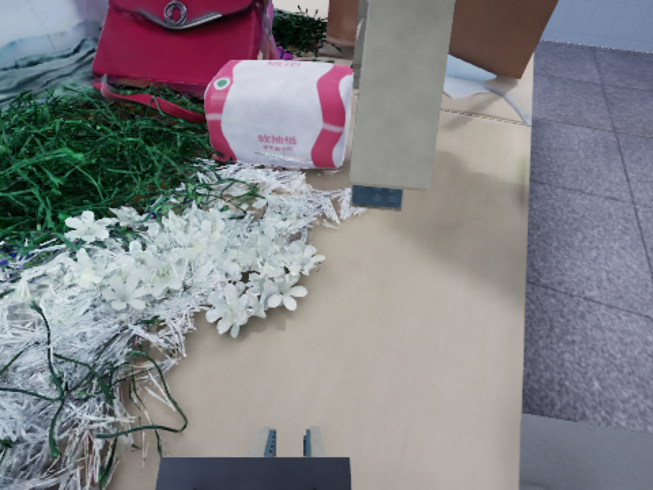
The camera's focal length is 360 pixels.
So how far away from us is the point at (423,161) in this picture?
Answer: 0.09 meters.
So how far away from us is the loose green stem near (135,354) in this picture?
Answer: 0.23 meters.
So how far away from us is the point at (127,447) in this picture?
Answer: 0.20 meters.
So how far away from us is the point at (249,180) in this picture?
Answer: 0.38 meters.
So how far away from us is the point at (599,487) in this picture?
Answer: 0.61 meters.
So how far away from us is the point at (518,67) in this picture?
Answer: 0.53 meters.
